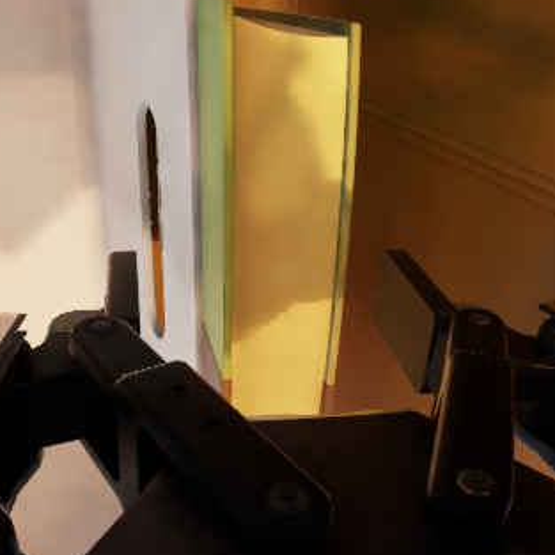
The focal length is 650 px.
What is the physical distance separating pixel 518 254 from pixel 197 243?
0.124 metres

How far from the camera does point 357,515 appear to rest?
8.4cm

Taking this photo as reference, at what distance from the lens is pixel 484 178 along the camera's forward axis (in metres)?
0.251

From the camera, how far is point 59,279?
1.165 feet

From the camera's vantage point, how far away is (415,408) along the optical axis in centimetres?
30.6

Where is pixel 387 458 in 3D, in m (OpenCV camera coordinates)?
(0.017, 0.027, 0.096)

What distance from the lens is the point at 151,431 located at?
3.61 inches

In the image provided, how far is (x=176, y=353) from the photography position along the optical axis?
0.820 ft

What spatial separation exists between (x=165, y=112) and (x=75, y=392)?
126 mm

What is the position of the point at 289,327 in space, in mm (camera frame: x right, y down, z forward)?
(4, 15, 192)

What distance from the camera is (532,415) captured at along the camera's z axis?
134 millimetres

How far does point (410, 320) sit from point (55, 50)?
0.246 meters

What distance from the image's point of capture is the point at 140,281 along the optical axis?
0.284m
